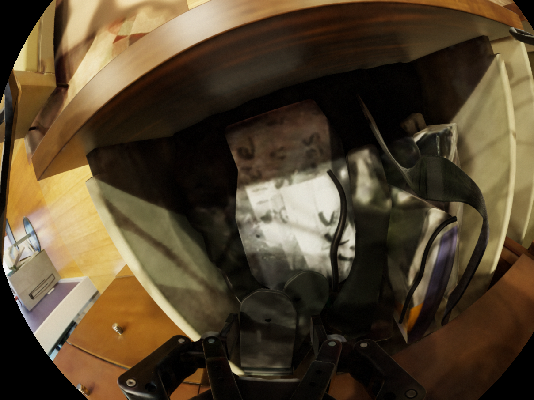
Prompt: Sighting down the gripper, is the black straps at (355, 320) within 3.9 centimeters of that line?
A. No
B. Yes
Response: A. No

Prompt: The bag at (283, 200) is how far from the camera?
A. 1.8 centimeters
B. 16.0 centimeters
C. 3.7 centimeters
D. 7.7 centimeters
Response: B. 16.0 centimeters

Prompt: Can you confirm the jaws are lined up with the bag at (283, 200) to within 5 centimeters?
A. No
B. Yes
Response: A. No

